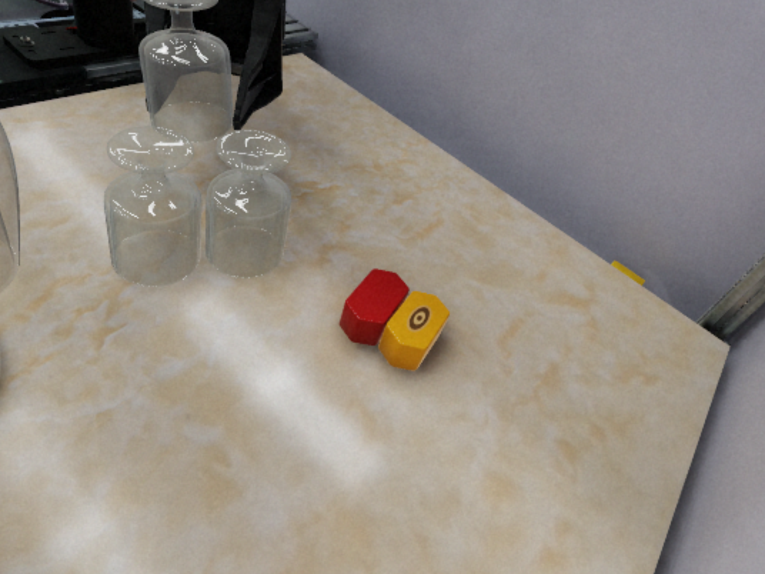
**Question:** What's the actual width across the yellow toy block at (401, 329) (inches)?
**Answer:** 1.6 in.

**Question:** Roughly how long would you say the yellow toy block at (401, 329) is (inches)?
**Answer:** 2.8 in.

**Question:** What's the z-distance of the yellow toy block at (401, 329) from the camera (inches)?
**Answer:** 16.6 in.

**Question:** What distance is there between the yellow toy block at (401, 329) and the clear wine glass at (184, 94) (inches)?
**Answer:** 10.0 in.

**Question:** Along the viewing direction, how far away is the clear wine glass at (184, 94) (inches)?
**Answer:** 16.3 in.

